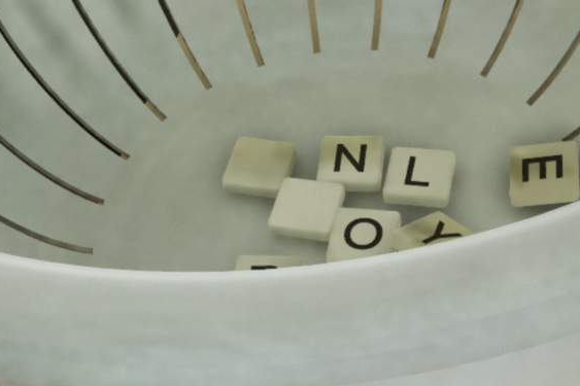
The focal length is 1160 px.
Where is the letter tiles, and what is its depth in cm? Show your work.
Location: (548, 170)
Edges: (510, 177), (578, 170)
Span in the image = √((578 − 510)² + (177 − 170)²) = 68 px
Actual span ≈ 1.9 cm
Depth = focal length × actual span ÷ span in the image = 1160 × 1.9 ÷ 68 = 32.4 cm
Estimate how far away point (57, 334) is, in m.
0.151
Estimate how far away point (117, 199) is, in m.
0.351
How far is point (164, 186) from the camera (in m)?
0.355
